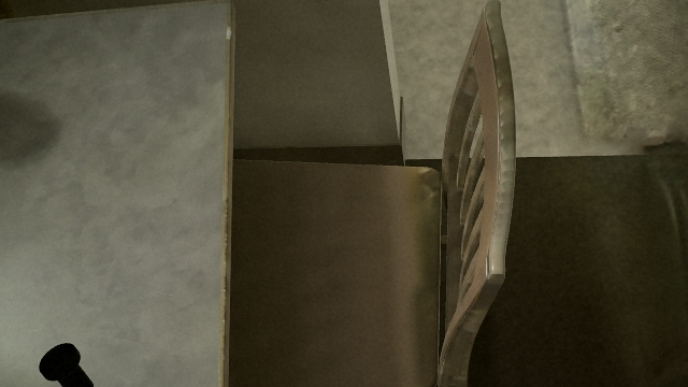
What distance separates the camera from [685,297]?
2.36 meters

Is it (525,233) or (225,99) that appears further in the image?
(525,233)

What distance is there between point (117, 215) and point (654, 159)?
1.26 metres

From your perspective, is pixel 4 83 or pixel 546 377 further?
pixel 546 377

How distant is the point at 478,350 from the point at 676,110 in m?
0.69

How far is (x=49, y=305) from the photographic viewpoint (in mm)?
1655

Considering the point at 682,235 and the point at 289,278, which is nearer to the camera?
the point at 289,278

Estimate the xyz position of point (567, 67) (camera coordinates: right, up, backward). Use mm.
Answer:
(490, 277, -2650)

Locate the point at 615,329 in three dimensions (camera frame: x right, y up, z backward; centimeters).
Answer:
(52.7, -26.4, -234.3)

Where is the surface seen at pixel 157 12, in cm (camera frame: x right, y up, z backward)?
(-29.1, 28.3, -188.4)

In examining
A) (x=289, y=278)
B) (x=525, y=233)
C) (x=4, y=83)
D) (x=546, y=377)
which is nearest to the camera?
(x=4, y=83)

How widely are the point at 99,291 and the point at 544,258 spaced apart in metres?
1.07

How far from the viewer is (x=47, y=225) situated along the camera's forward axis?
1718 millimetres

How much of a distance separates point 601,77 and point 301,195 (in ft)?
2.94

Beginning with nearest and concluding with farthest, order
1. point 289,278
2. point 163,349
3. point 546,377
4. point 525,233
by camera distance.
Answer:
1. point 163,349
2. point 289,278
3. point 546,377
4. point 525,233

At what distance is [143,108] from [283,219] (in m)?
0.35

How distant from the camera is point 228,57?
5.990 ft

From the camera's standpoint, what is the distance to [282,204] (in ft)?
6.70

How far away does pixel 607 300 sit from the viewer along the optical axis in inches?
93.46

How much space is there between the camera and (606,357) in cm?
231.8

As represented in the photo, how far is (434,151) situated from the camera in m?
2.58

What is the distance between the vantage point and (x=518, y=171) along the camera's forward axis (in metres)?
2.54

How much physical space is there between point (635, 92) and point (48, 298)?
4.730ft
